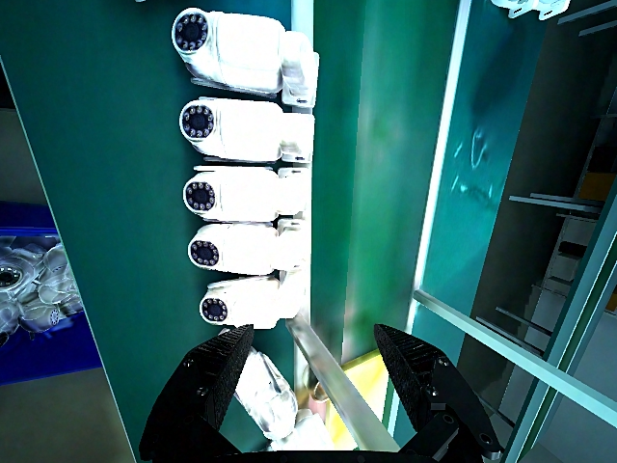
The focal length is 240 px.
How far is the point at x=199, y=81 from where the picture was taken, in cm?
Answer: 32.8cm
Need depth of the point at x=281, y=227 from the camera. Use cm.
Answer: 48.7cm
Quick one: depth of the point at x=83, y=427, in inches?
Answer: 44.2in
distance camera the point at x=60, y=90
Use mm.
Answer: 307mm
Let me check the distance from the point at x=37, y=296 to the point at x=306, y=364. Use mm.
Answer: 889mm
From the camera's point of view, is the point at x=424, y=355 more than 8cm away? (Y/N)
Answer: Y
